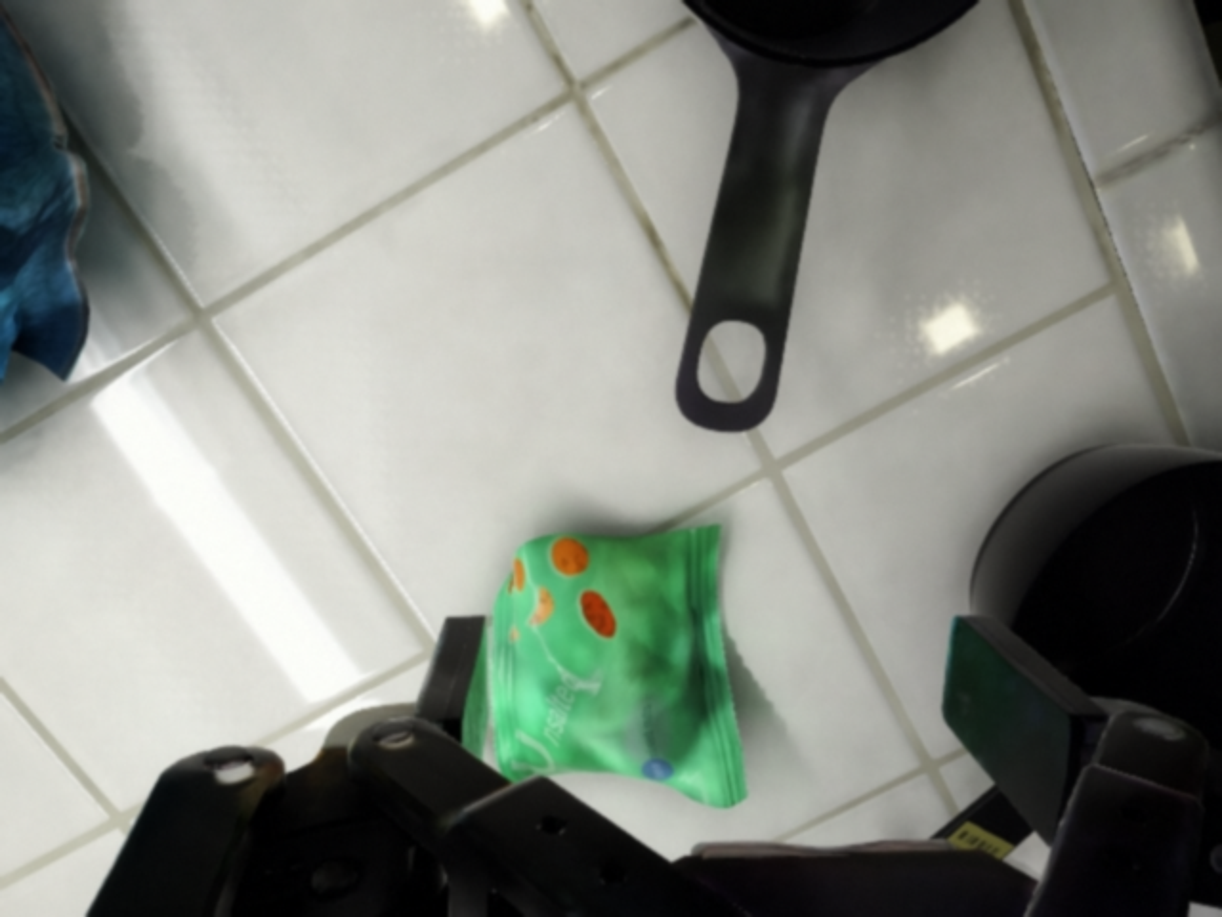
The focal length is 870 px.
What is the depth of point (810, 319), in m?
0.230
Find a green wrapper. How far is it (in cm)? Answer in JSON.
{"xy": [646, 619], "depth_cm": 23.5}
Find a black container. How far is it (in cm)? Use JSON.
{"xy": [768, 159], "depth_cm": 17.5}
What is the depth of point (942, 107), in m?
0.217
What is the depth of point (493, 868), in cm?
8.5
